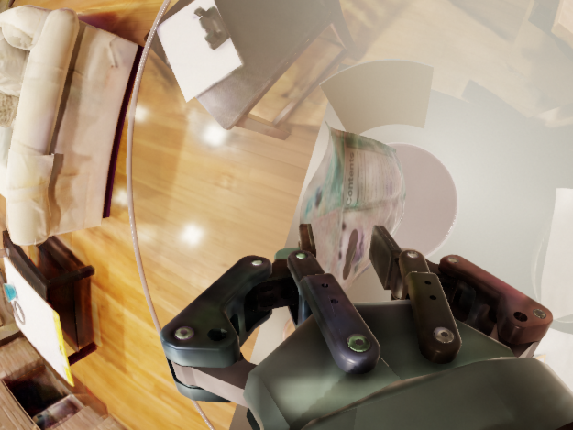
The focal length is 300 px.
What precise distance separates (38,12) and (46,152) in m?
0.635

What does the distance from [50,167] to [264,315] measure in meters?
1.439

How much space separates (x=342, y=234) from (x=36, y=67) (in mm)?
1396

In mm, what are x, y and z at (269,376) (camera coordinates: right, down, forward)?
(-4, 40, 68)

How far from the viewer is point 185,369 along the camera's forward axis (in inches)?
2.99

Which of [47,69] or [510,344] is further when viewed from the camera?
[47,69]

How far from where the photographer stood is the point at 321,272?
0.112 metres

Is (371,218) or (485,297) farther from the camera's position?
(371,218)

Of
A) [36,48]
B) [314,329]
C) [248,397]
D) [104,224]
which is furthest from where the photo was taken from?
[104,224]

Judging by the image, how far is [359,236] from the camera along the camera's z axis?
24.8 cm

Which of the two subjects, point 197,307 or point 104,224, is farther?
point 104,224

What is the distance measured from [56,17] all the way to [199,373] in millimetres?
1454

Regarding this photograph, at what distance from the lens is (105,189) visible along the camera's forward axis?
4.860 ft

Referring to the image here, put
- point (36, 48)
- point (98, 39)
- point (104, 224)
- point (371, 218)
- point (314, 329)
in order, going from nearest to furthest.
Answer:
1. point (314, 329)
2. point (371, 218)
3. point (36, 48)
4. point (98, 39)
5. point (104, 224)

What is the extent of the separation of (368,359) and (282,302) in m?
0.061

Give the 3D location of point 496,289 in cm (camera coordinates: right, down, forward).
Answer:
(8.2, 2.9, 9.5)

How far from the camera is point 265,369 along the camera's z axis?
0.229ft

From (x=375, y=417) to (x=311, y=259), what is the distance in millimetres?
87

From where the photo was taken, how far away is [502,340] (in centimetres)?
8.0

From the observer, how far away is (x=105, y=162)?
141.3 centimetres

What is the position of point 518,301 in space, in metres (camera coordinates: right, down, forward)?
(0.086, 0.033, 0.086)

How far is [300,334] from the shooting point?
84 millimetres

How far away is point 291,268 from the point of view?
0.390 ft
